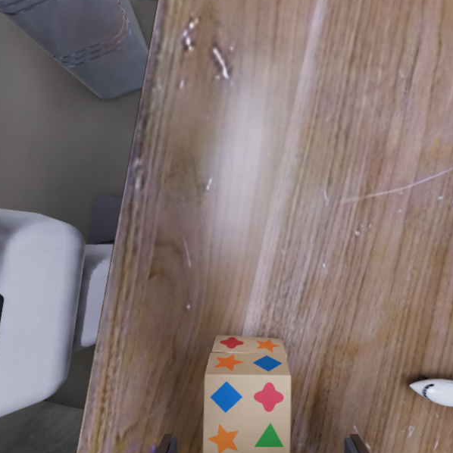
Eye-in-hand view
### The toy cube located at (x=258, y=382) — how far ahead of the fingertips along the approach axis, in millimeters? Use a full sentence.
Counting only the direction the gripper points, the toy cube located at (x=258, y=382) is ahead of the jaw tips by 18 mm.

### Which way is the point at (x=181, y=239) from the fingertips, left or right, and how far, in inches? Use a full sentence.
Taken left-right from the claw, the point at (x=181, y=239) is located 2.2 in left.

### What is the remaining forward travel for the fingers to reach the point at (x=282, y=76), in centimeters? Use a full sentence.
Counting only the direction the gripper points, the point at (x=282, y=76) is ahead of the jaw tips by 6.7 cm.

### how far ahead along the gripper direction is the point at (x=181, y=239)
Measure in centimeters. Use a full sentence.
Projected onto the approach axis, the distance from the fingertips to the point at (x=181, y=239) comes to 6.8 cm.

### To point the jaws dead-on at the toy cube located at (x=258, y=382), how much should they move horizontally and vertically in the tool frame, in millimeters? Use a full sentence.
The sideways and vertical offset from the gripper's axis to the toy cube located at (x=258, y=382) is 1 mm left and 22 mm up.

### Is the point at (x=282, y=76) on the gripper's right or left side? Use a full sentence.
To bring the tool in line with the point at (x=282, y=76), nudge it right.

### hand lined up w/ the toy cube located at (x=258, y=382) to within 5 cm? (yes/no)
Yes

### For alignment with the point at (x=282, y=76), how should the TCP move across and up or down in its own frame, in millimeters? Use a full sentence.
The in-plane displacement from the gripper axis to the point at (x=282, y=76) amounts to 17 mm right and 214 mm up.

